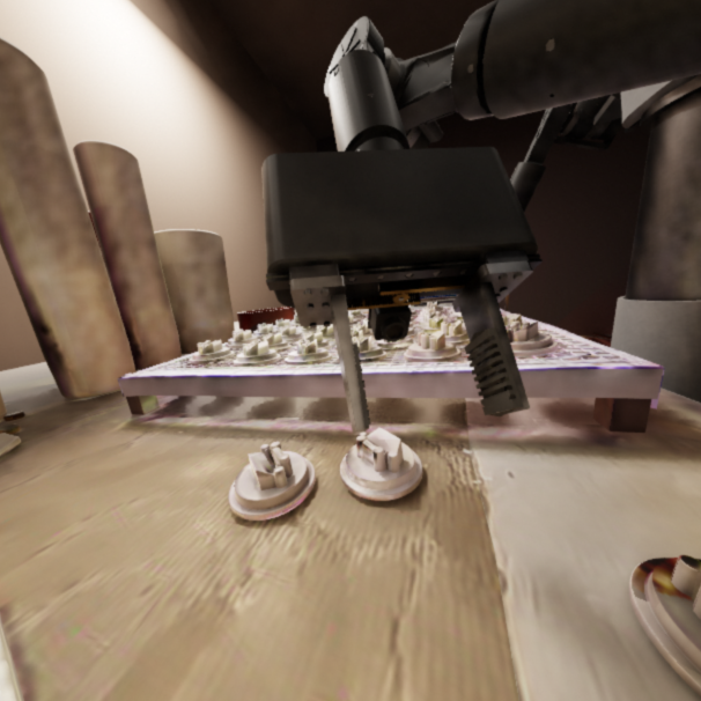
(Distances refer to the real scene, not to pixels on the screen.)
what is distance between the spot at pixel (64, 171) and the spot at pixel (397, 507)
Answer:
0.707 metres.
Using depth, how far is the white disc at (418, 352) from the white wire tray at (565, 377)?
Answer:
0.133 metres.
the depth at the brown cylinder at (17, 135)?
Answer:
0.390 metres.
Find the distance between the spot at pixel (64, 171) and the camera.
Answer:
0.437 metres.
